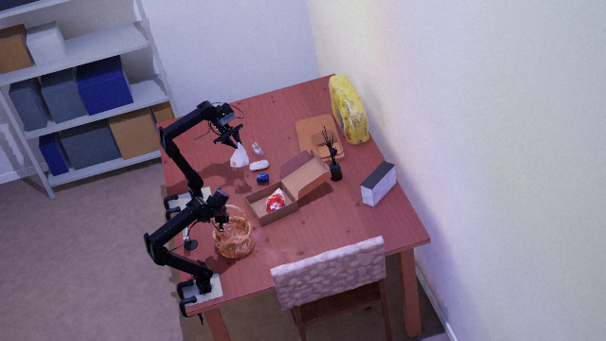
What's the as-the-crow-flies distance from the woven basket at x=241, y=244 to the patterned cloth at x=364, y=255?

The distance is about 0.55 meters.

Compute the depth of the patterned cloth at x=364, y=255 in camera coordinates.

2.99 meters or so.

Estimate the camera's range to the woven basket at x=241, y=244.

It's about 3.17 meters away.

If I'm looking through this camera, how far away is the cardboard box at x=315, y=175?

About 3.44 meters.

